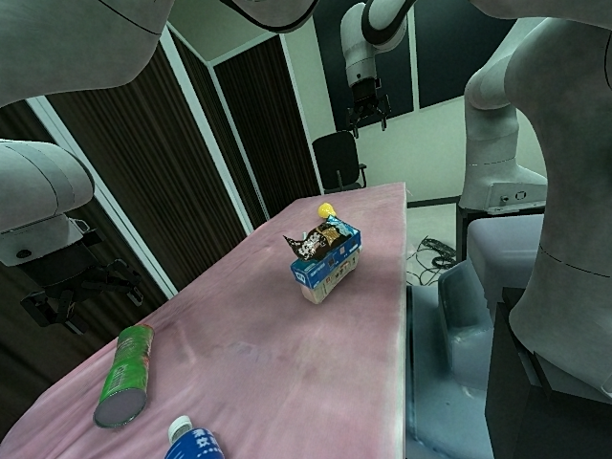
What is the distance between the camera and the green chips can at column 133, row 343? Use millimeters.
440mm.

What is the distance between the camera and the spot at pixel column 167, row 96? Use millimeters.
848mm.

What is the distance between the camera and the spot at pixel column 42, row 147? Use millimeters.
256mm.

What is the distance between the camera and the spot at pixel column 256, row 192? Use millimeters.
1631mm.

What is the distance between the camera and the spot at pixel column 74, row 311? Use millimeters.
513mm.

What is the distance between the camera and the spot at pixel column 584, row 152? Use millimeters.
183mm.

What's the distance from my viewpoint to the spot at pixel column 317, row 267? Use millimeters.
435mm.

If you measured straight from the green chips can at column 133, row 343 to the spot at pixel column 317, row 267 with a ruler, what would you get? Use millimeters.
445mm.

